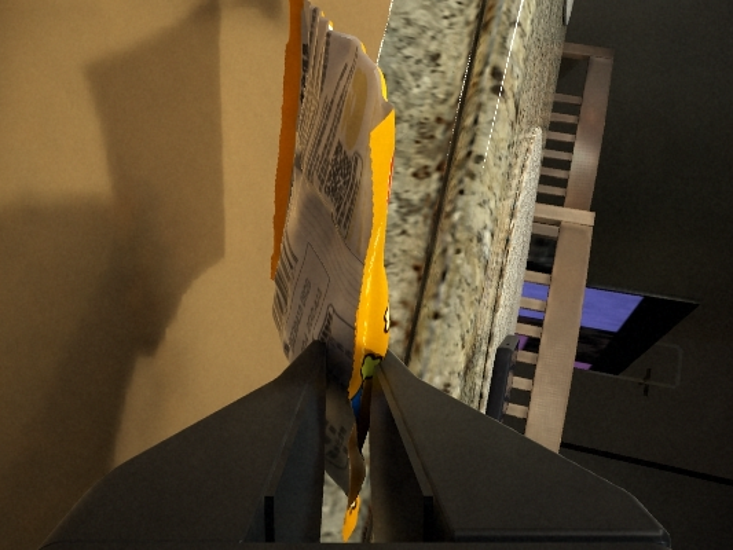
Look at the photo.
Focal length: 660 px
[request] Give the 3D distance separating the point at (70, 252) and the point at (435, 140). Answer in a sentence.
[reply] Taking depth into account, the point at (70, 252) and the point at (435, 140) are 30.6 centimeters apart.
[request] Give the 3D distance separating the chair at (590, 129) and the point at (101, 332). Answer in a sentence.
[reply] Taking depth into account, the chair at (590, 129) and the point at (101, 332) are 150.0 centimeters apart.
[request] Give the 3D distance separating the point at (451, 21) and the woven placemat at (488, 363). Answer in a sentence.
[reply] Taking depth into account, the point at (451, 21) and the woven placemat at (488, 363) are 25.2 centimeters apart.
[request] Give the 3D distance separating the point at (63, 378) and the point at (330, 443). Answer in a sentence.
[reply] Taking depth into account, the point at (63, 378) and the point at (330, 443) are 7.9 centimeters apart.
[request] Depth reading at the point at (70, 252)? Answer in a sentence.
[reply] Measured from the camera, the point at (70, 252) is 16.6 centimeters away.
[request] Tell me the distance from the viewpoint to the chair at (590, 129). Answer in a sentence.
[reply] The distance between the lens and the chair at (590, 129) is 151.9 centimeters.
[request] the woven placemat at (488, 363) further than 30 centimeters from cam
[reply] yes
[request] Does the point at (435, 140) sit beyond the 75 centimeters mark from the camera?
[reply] no
